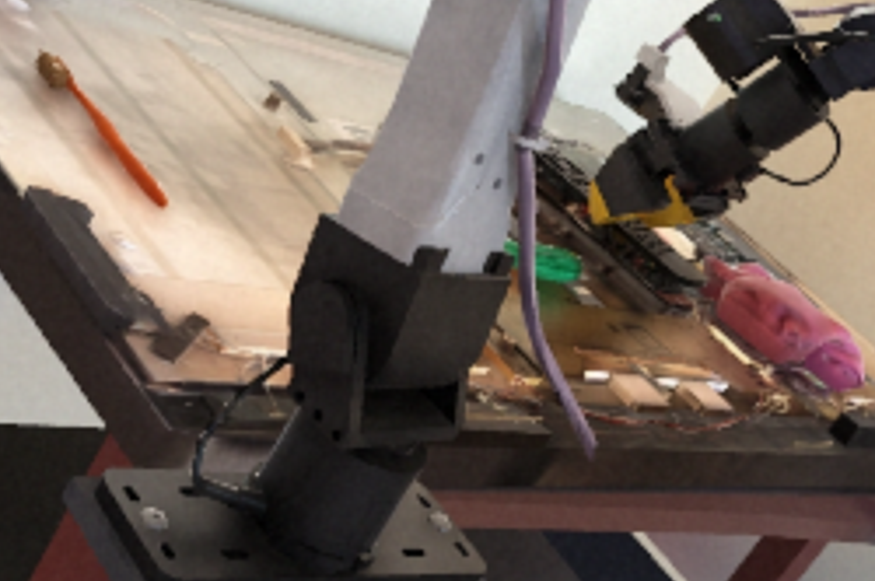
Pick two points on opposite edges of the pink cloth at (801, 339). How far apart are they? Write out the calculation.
Real span ≈ 16.9 cm
Edge pixels: (704, 258), (859, 388)
Span in the image = √((859 − 704)² + (388 − 258)²) = 202 px
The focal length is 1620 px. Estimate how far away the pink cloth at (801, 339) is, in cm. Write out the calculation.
Distance = focal length × real span ÷ span in the image = 1620 × 16.9 ÷ 202 = 135.5 cm
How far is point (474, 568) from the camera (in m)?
0.787
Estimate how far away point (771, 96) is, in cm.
124.2
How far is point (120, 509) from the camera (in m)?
0.683
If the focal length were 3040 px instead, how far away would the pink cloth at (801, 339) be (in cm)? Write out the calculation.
Distance = focal length × real span ÷ span in the image = 3040 × 16.9 ÷ 202 = 254.3 cm
